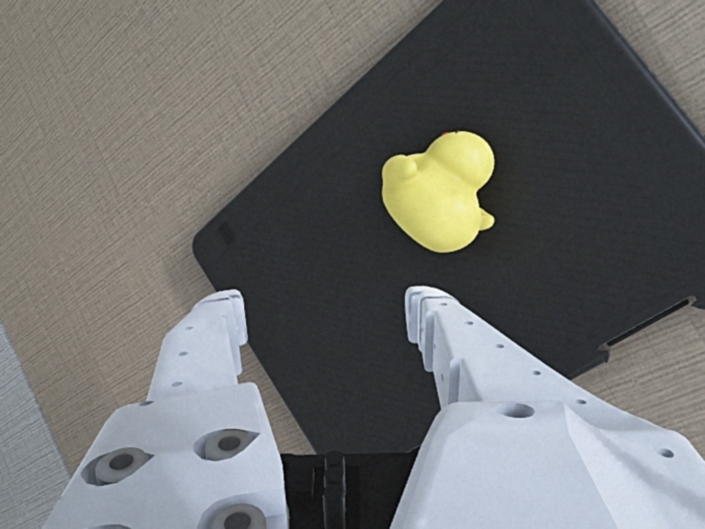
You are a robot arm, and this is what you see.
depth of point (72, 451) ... 28.6 centimeters
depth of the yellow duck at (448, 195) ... 14.1 centimeters
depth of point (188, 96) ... 23.0 centimeters
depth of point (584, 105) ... 15.2 centimeters
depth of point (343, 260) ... 18.7 centimeters
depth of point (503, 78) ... 15.9 centimeters
